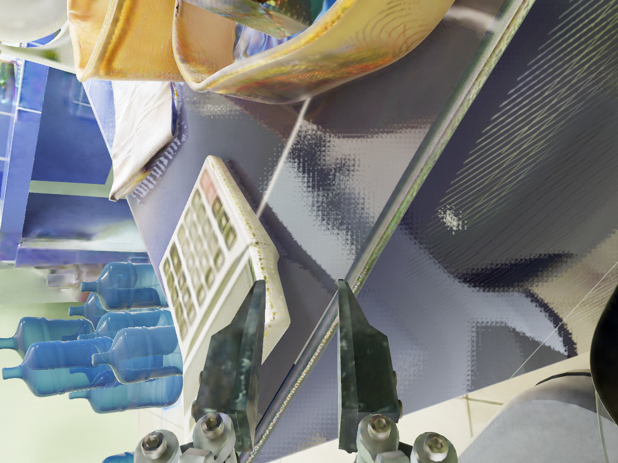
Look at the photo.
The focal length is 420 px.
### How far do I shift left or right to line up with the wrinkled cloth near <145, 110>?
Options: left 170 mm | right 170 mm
left 170 mm

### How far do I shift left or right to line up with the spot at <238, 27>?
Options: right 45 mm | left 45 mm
left 45 mm

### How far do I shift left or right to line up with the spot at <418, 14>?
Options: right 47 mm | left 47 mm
right 47 mm

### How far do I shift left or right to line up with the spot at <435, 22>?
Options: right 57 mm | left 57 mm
right 57 mm

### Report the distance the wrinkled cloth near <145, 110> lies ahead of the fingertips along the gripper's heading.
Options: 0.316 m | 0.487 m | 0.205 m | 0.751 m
0.316 m

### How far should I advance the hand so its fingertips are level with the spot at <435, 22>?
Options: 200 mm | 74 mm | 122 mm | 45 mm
74 mm

